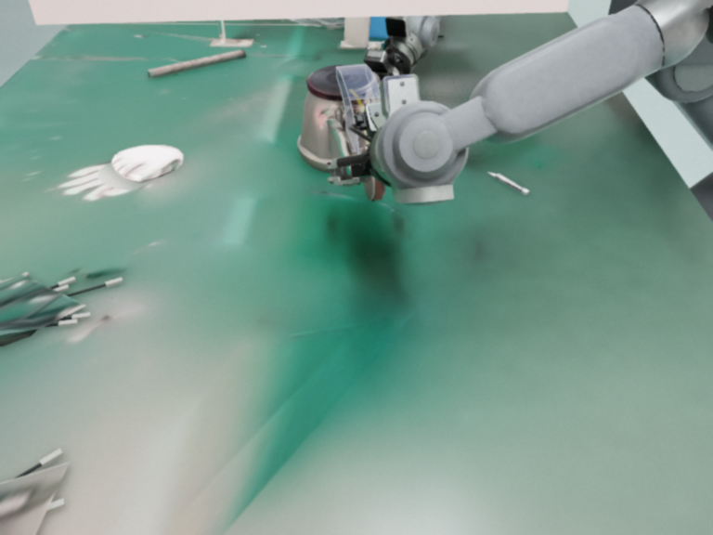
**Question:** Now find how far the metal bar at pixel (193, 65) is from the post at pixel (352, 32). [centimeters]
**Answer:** Best guess: 38.0 cm.

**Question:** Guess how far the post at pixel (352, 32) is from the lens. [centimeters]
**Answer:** Estimated at 153.4 cm.

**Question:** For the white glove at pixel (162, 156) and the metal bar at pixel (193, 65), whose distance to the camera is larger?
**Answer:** The metal bar lies farther out.

